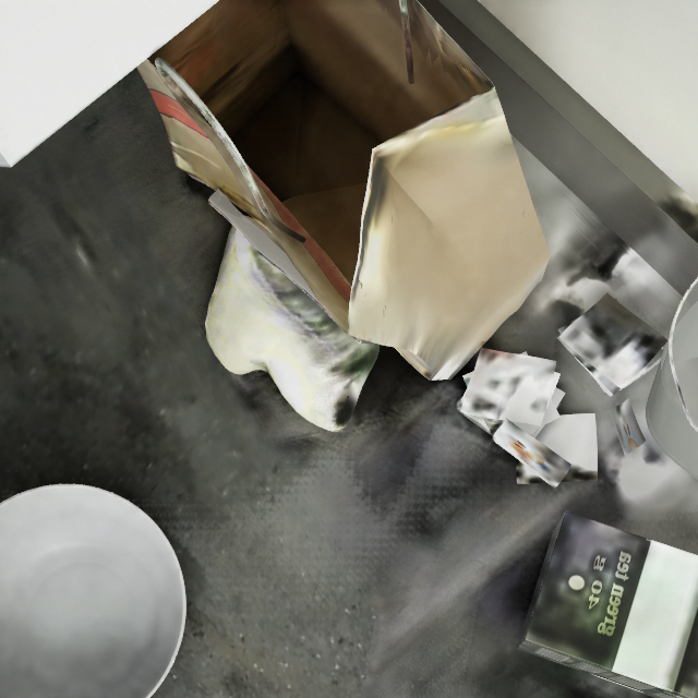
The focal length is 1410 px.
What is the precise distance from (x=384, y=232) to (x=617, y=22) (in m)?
0.22

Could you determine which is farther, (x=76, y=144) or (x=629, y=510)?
(x=76, y=144)

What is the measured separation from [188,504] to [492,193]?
337 mm

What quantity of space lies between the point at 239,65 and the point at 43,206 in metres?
0.20

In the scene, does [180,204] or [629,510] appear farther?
[180,204]

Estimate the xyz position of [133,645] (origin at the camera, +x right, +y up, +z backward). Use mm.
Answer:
(-152, -208, -991)

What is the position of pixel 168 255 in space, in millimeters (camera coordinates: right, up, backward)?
(-138, 71, -1072)

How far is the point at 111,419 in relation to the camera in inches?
40.94

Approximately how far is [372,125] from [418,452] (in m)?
0.25

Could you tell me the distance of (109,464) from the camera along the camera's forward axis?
40.58 inches

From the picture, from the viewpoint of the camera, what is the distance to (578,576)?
0.90 metres

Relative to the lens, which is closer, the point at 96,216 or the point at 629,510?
the point at 629,510

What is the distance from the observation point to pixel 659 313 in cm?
103.8

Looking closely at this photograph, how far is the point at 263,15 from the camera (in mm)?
1005

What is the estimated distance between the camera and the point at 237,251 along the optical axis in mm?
1038

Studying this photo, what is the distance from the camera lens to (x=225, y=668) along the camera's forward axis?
0.99 m

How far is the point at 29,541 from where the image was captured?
39.45 inches

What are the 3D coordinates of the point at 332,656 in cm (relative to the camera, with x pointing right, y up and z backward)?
(-1.2, -21.5, -98.4)

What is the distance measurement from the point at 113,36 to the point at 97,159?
53.2 centimetres

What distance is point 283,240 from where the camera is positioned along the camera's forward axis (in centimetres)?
76.9

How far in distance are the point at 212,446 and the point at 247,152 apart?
23.3cm
